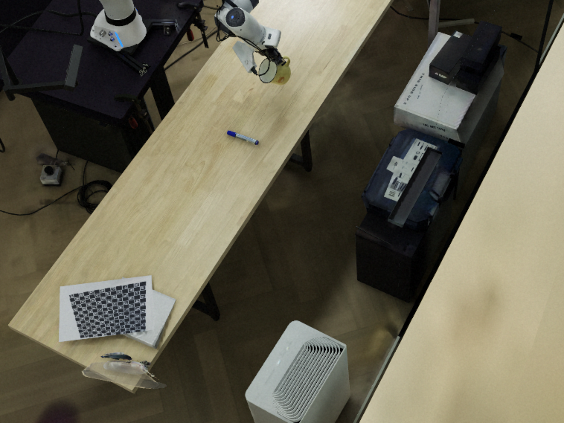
[request] How far away does the black box at (x=488, y=39) sit from the point where this was shot (m)?
[reply] 3.49 meters
[request] As seen in the photo, which lies farther from the camera: point (x=460, y=111) or the checkerboard pattern sheet at (x=102, y=317)?
[reply] point (x=460, y=111)
[request] depth check: the air purifier at (x=317, y=384) vs point (x=53, y=372), which is farther
[reply] point (x=53, y=372)
